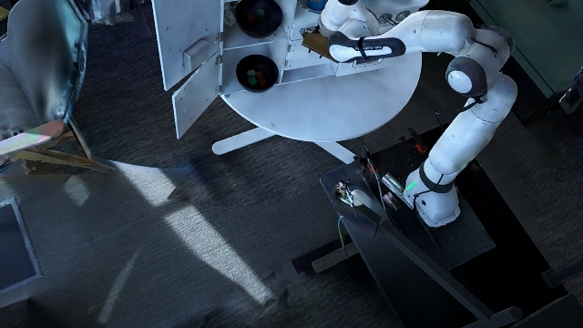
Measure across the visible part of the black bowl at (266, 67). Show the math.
Real span ≈ 16.9 cm
Opposite edges: (236, 74), (278, 74)
Span in pixels = 278 - 236 = 42 px
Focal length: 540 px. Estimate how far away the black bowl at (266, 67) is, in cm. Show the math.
Depth = focal length × real span / span in pixels = 540 × 16.9 / 42 = 217.3 cm
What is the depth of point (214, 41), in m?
1.834
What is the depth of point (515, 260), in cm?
193.2
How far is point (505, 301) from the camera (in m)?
1.858
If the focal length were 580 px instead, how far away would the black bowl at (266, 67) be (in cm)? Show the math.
Depth = focal length × real span / span in pixels = 580 × 16.9 / 42 = 233.4 cm
